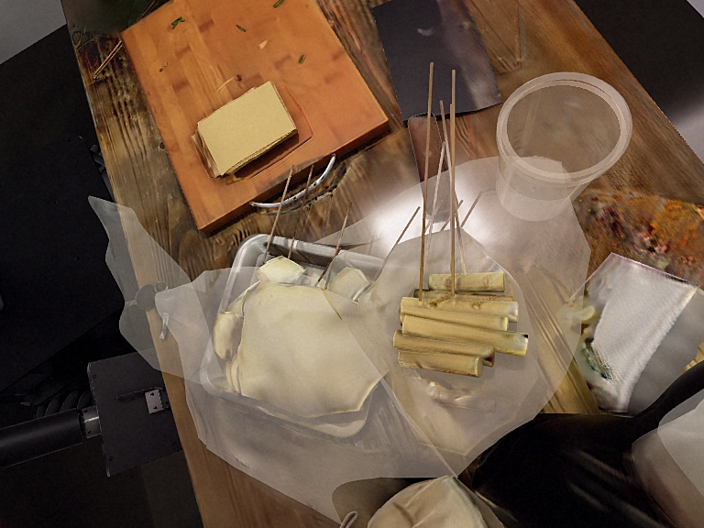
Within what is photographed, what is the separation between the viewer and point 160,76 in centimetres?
59.3

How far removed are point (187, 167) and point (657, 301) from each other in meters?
0.508

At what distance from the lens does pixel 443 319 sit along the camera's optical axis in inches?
14.71

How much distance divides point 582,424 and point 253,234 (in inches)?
14.37

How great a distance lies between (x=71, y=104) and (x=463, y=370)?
6.013 feet

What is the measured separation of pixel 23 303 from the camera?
3.517 ft

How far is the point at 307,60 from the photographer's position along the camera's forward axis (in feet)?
1.803

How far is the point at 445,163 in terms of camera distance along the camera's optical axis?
18.88 inches

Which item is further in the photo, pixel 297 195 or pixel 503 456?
pixel 297 195

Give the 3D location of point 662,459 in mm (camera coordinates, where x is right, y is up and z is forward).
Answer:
(206, -130, 307)

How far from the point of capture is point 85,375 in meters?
1.333

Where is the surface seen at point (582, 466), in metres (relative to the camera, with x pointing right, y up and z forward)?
(0.165, -0.145, 0.328)

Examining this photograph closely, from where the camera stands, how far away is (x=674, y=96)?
1183mm

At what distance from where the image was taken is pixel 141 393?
0.566m

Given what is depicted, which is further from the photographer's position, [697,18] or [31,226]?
[697,18]

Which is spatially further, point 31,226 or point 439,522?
point 31,226

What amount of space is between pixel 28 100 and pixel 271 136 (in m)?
1.722
